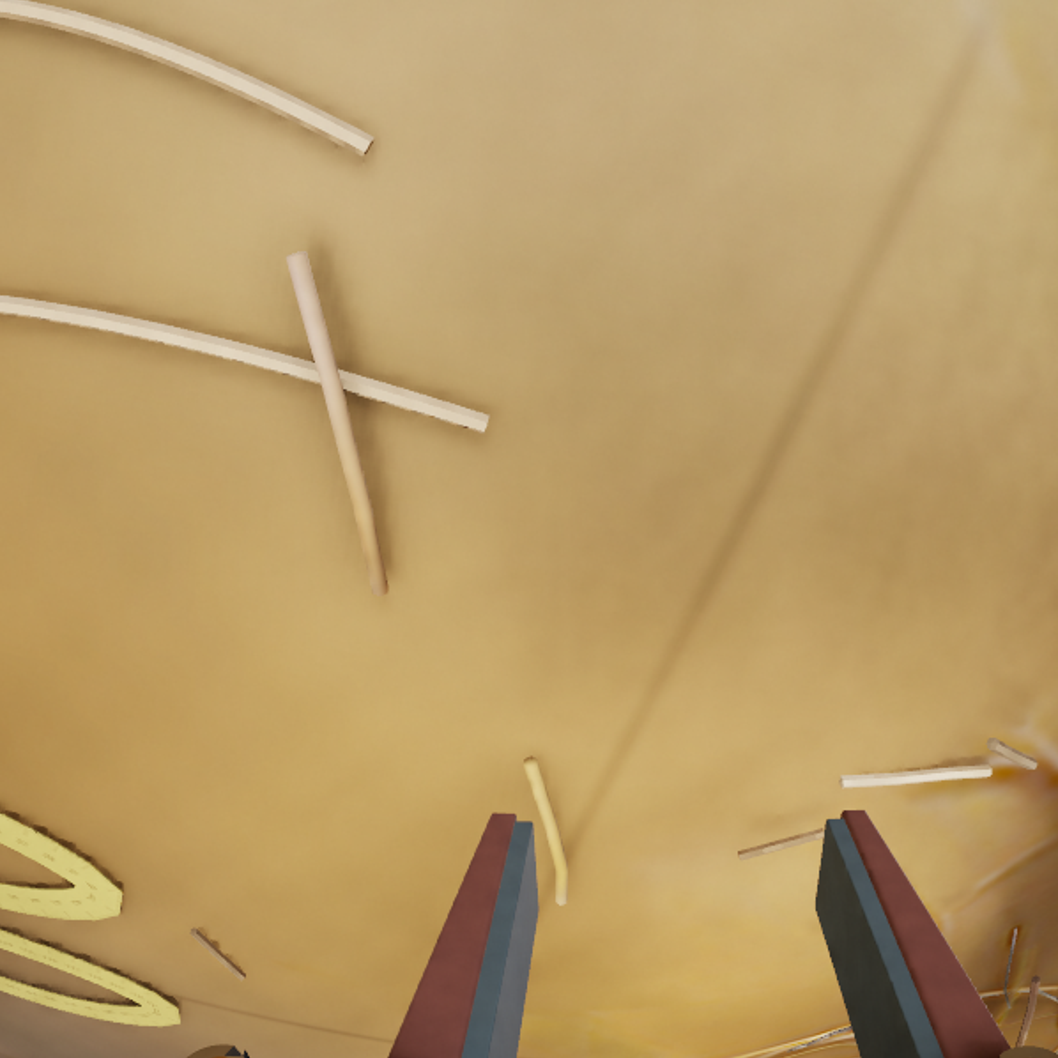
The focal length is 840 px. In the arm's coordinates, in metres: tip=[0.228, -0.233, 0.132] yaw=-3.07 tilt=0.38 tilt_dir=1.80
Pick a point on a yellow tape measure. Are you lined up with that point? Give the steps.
Yellow tape measure: pixel (92, 899)
Where the gripper would land: (656, 683)
Offset right in the image ~ -0.181 m
Offset up in the image ~ -0.086 m
Image right, in the arm's axes = (cos(yaw), sin(yaw)) = (cos(-3.07), sin(-3.07)) = (-0.997, -0.072)
Image up, in the arm's axes = (-sin(yaw), cos(yaw)) = (0.072, -0.997)
Move = offset right * image right + offset up * image up = -0.181 * (-0.997, -0.072) + (-0.086) * (0.072, -0.997) = (0.174, 0.099) m
Target = tip + move = (0.228, -0.233) + (0.174, 0.099) = (0.402, -0.134) m
Distance to move = sqrt(0.174**2 + 0.099**2) = 0.200 m
Lined up (within 0.02 m)? 0.200 >= 0.02, so no
